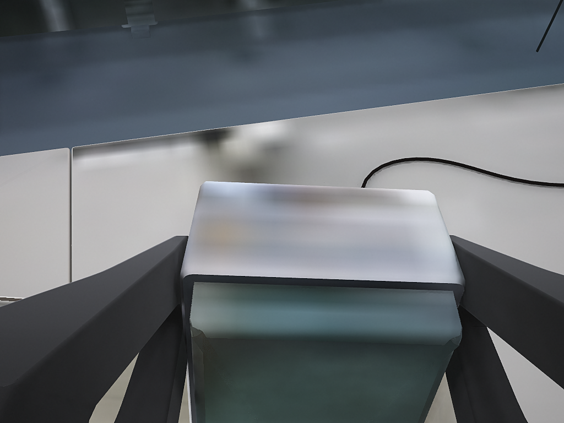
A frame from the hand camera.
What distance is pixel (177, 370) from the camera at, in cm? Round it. 11
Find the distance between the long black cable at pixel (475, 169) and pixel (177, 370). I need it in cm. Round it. 37
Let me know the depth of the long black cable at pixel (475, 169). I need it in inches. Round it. 18
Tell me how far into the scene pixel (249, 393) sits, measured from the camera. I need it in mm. 111
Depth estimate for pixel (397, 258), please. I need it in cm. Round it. 11
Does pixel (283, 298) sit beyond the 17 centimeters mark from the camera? No
